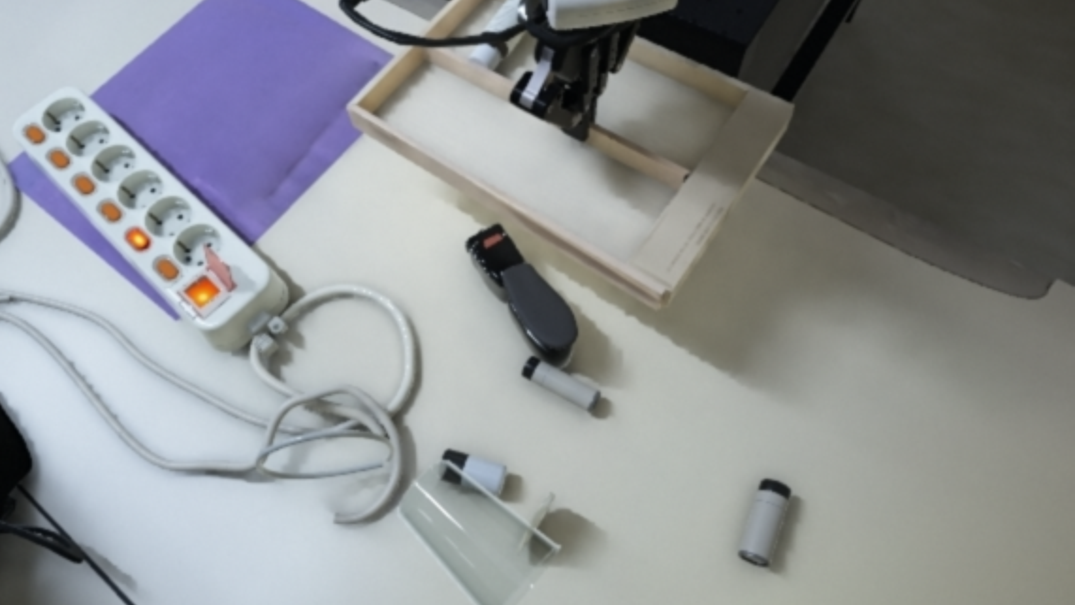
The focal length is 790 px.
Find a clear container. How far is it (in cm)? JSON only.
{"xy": [465, 504], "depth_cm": 51.6}
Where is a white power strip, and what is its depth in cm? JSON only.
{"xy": [95, 155], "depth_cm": 69.8}
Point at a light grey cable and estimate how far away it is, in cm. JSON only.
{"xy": [34, 298], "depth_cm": 67.8}
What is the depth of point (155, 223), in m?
0.68
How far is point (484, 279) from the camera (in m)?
0.65
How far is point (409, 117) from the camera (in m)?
0.62
